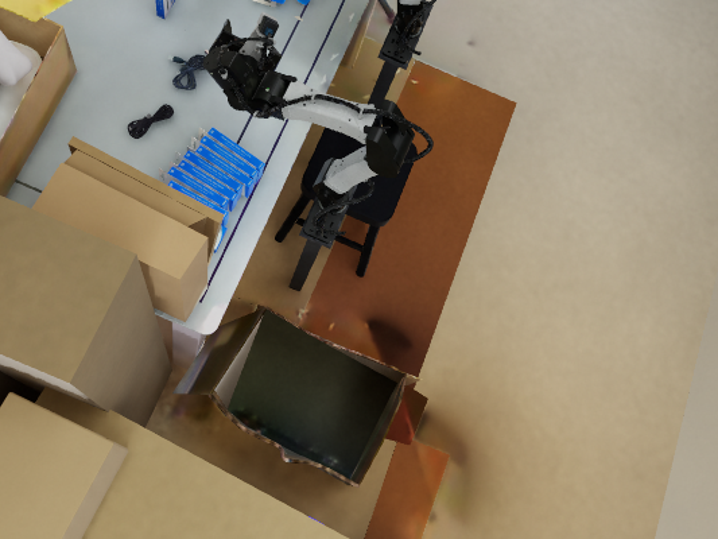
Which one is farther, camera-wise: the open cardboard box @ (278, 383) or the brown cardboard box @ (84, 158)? open cardboard box
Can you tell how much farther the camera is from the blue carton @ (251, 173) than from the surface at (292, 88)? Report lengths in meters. 0.31
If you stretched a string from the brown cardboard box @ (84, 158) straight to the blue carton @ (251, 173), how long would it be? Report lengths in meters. 0.44
